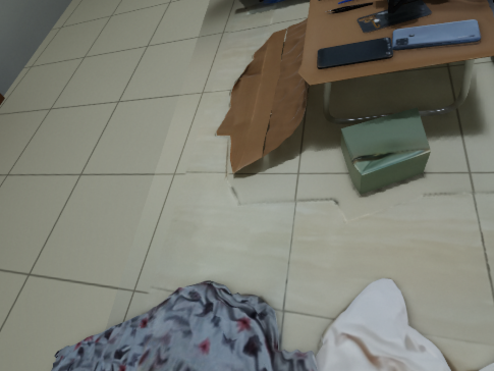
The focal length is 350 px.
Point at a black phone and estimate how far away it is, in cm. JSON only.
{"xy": [339, 59], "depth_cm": 83.4}
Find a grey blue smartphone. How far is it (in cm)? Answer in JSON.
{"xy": [454, 30], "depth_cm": 76.5}
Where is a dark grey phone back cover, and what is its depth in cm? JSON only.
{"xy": [420, 6], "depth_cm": 85.7}
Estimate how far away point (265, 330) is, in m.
0.754
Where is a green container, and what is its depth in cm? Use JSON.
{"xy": [400, 137], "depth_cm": 84.8}
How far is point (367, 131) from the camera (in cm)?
89.3
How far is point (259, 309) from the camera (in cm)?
79.9
